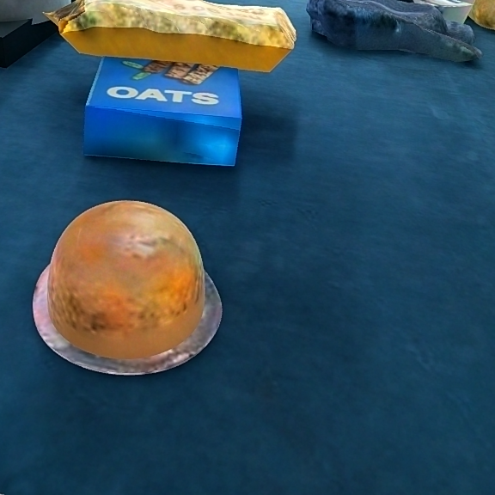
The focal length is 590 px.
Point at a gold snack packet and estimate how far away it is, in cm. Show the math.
Location: (200, 22)
Edge pixels: (49, 18), (294, 41)
Size in the image = sqrt((294 - 49)^2 + (41 - 18)^2) = 246 px
Actual size: about 18.4 cm
Distance from the camera = focal length * actual size / size in the image = 590 * 18.4 / 246 = 44.1 cm
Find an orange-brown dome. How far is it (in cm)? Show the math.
Location: (147, 316)
Edge pixels: (37, 329), (200, 257)
Size in the image = sqrt((200 - 37)^2 + (329 - 257)^2) = 178 px
Actual size: about 8.2 cm
Distance from the camera = focal length * actual size / size in the image = 590 * 8.2 / 178 = 27.2 cm
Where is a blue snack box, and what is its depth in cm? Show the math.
Location: (137, 127)
Edge pixels: (86, 104), (241, 117)
Size in the image = sqrt((241 - 86)^2 + (117 - 104)^2) = 156 px
Actual size: about 9.8 cm
Distance from the camera = focal length * actual size / size in the image = 590 * 9.8 / 156 = 37.1 cm
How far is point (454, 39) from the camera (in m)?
0.592
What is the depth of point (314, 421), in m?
0.251
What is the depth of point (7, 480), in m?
0.217
